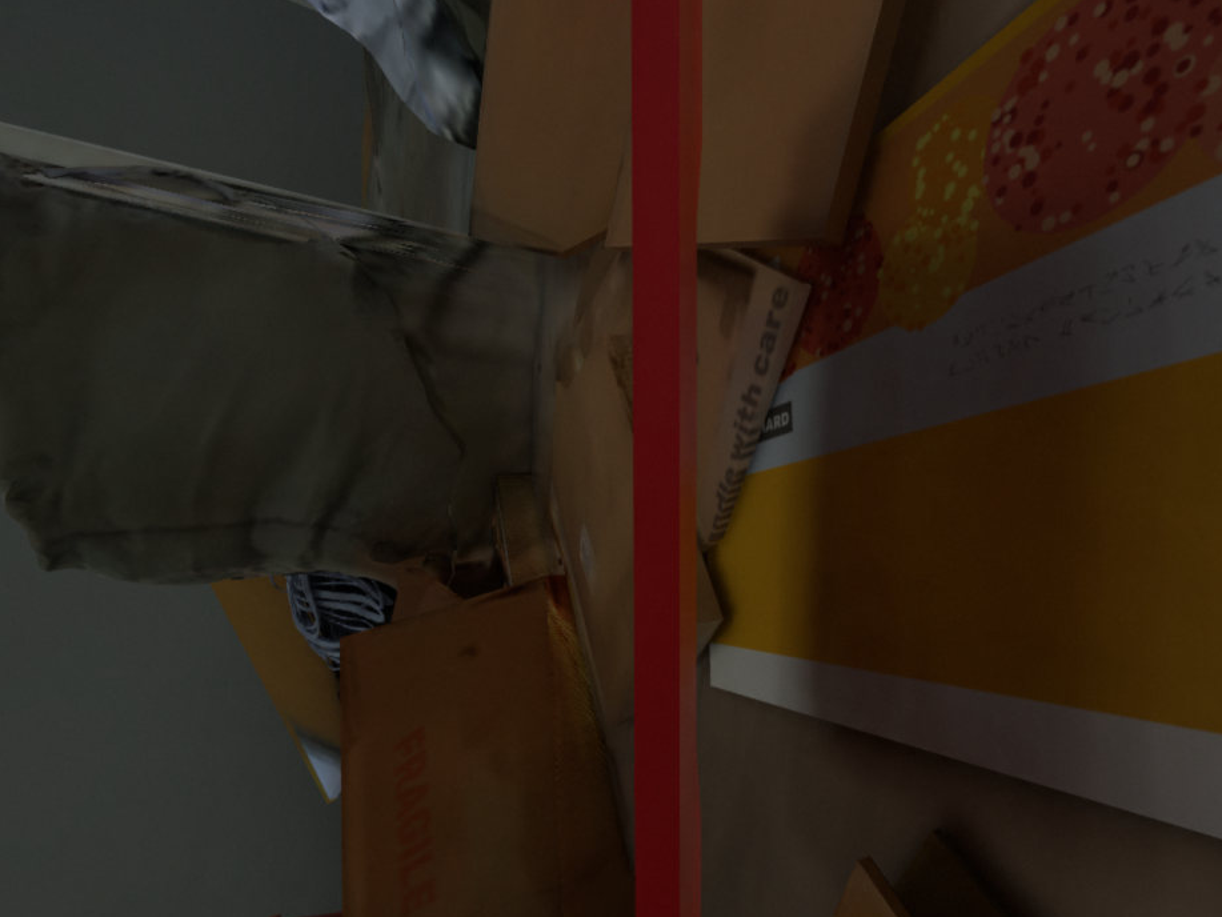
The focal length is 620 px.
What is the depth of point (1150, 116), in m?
0.198
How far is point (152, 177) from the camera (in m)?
0.589
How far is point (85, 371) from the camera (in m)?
0.573
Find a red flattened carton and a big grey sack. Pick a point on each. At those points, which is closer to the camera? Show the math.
Red flattened carton: at (678, 835), depth ≈ 8.3 cm
Big grey sack: at (116, 371), depth ≈ 58.5 cm
Compare the depths: 8.3 < 58.5
Closer: red flattened carton
